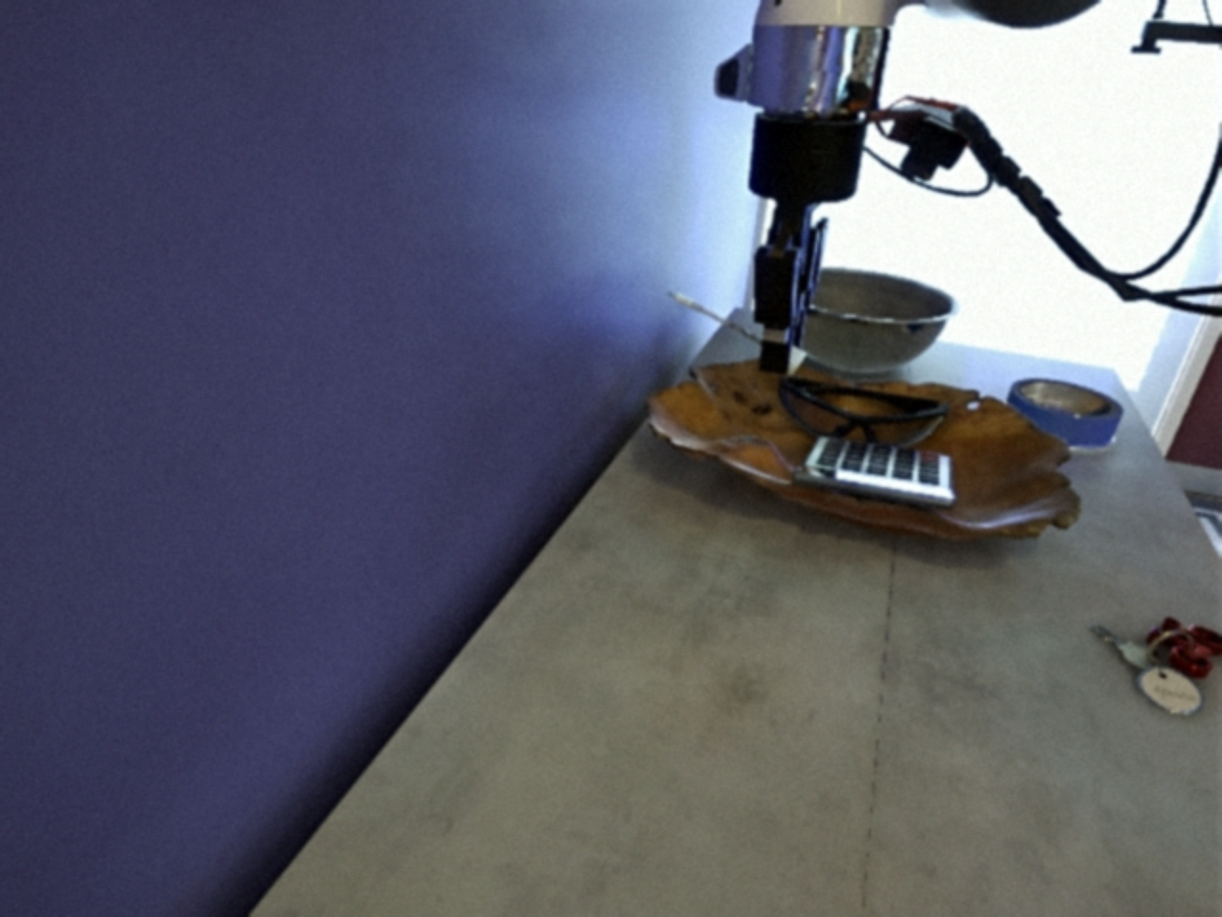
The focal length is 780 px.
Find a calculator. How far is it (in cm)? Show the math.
Location: (837, 470)
Opposite edges: (805, 457), (952, 483)
Span in the image = sqrt((952 - 805)**2 + (483 - 457)**2) = 149 px
Physical span ~ 10.3 cm
Distance = focal length * physical span / span in the image = 780 * 10.3 / 149 = 53.9 cm
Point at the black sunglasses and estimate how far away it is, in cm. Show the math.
Location: (818, 419)
Opposite edges: (781, 402), (937, 428)
Span in the image = sqrt((937 - 781)**2 + (428 - 402)**2) = 158 px
Physical span ~ 12.6 cm
Distance = focal length * physical span / span in the image = 780 * 12.6 / 158 = 62.2 cm
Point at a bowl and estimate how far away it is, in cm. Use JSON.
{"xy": [867, 339], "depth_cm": 77.5}
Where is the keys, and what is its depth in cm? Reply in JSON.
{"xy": [1169, 690], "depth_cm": 43.3}
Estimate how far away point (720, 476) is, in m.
0.625
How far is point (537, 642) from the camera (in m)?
0.445
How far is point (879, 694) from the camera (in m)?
0.424
